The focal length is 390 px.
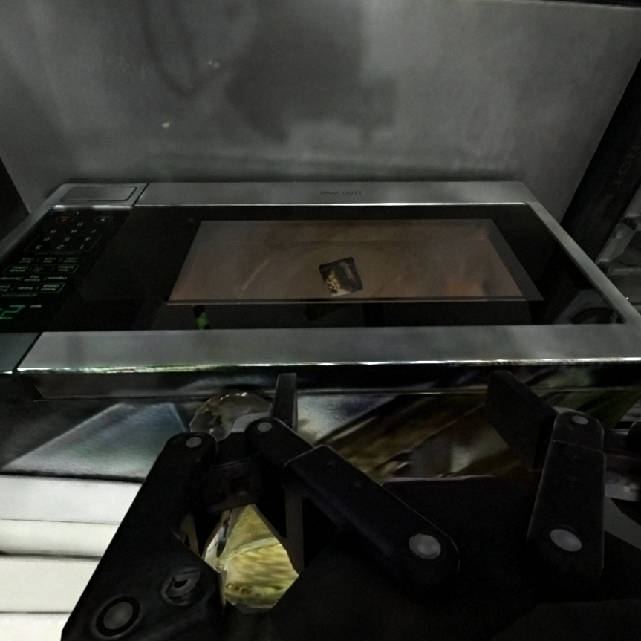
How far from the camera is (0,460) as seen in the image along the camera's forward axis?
1.098ft

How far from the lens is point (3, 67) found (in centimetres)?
42.1

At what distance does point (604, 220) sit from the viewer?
0.470 meters

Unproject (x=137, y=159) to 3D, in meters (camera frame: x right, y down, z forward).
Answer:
(-0.214, -0.188, 0.481)

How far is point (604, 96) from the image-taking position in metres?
0.436

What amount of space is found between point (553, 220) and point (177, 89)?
0.416m

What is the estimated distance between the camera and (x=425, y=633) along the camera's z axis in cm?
5.8

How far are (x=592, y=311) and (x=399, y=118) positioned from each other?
0.962 feet

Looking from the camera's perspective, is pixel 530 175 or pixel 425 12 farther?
pixel 530 175

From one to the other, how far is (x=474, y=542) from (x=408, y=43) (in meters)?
0.465

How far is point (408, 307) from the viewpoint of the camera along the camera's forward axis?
1.001ft

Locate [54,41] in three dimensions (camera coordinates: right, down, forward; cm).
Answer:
(-25.8, -27.0, 40.7)

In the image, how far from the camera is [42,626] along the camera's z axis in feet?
0.885

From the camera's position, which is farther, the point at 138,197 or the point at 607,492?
the point at 138,197

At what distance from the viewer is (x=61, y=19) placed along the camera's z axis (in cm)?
39.6

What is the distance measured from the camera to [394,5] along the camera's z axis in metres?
0.387

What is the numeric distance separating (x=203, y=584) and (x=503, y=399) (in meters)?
0.120

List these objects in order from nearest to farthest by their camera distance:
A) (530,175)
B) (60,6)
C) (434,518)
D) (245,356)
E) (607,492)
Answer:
(434,518)
(607,492)
(245,356)
(60,6)
(530,175)

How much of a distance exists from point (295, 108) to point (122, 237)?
230 millimetres

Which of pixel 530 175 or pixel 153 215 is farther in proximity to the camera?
pixel 530 175

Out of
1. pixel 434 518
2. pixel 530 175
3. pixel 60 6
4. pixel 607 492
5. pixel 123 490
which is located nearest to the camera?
pixel 434 518

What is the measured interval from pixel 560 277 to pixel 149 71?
0.447 meters

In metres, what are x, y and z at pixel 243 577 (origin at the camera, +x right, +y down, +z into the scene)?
(-0.087, 0.292, 0.437)
